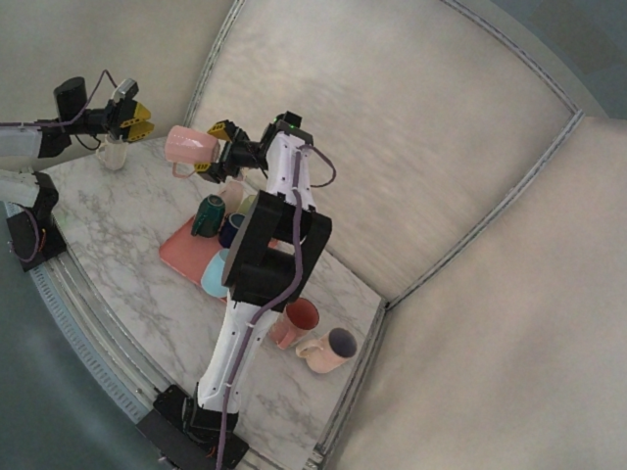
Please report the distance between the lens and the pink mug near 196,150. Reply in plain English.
Roughly 520 mm.

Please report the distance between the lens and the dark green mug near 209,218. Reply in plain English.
Roughly 720 mm.

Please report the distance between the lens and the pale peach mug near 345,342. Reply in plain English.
Roughly 661 mm.

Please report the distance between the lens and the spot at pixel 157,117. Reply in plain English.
Roughly 936 mm.

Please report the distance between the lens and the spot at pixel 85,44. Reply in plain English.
Roughly 449 mm.

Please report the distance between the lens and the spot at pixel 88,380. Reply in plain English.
Roughly 348 mm.

